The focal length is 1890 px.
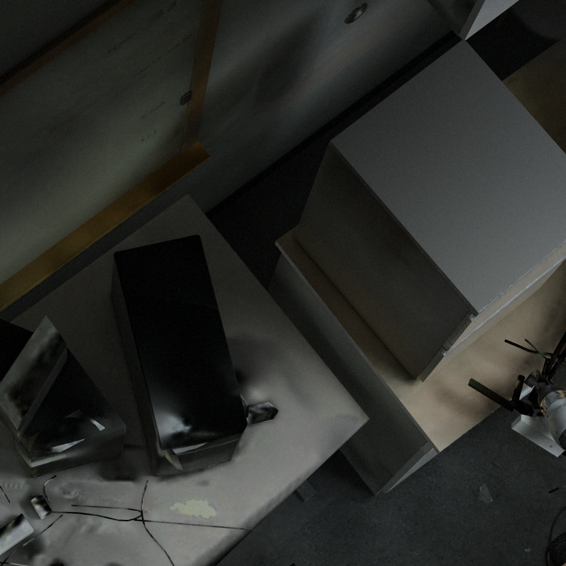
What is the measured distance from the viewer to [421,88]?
397.9 centimetres

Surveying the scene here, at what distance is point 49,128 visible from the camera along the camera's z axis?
3.705 meters

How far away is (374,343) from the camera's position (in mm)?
4526

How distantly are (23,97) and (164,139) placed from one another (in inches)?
37.00

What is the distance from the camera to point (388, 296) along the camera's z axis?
4265 millimetres

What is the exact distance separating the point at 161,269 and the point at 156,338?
0.533ft

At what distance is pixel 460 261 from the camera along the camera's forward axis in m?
3.884

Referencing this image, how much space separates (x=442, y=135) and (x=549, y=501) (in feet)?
5.768

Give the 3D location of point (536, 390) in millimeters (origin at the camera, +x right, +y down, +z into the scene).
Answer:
(579, 245, 4314)

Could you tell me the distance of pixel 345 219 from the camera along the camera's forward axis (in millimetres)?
4165

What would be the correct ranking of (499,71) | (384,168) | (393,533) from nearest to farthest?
(384,168) → (393,533) → (499,71)

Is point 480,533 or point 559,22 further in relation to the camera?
point 559,22

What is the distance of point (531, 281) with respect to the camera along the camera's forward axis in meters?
4.212

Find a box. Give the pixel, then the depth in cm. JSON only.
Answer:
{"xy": [40, 364], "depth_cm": 410.3}

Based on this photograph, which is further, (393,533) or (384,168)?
(393,533)

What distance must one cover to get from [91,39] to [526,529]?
2457 mm

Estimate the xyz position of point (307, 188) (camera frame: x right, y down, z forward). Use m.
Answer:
(0.072, -0.278, 5.559)

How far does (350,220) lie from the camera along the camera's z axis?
13.585ft
